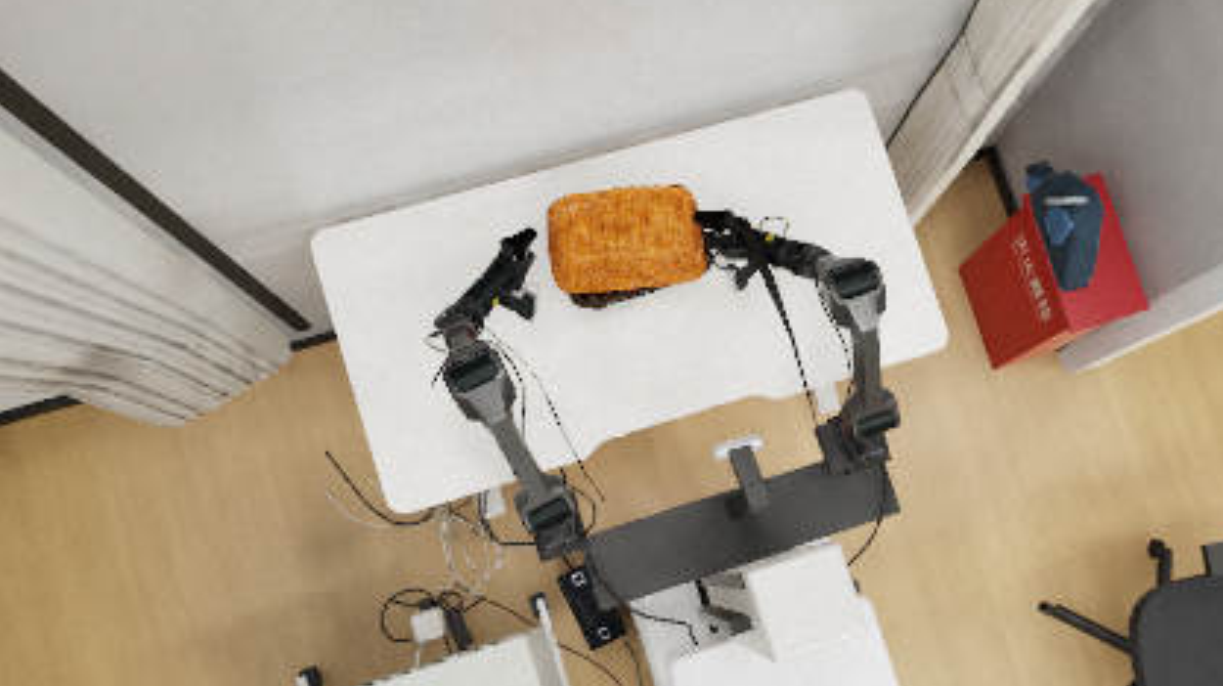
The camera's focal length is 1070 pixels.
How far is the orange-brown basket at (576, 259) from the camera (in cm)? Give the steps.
Physical size ≈ 19.2 cm
Edges: (618, 187), (629, 289)
Apparent size = sqrt((629 - 618)^2 + (289 - 187)^2) = 103 px
Depth = focal length * physical size / apparent size = 1070 * 19.2 / 103 = 199.5 cm
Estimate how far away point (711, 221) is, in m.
2.043
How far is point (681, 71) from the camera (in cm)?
201.6
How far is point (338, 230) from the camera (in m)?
2.153
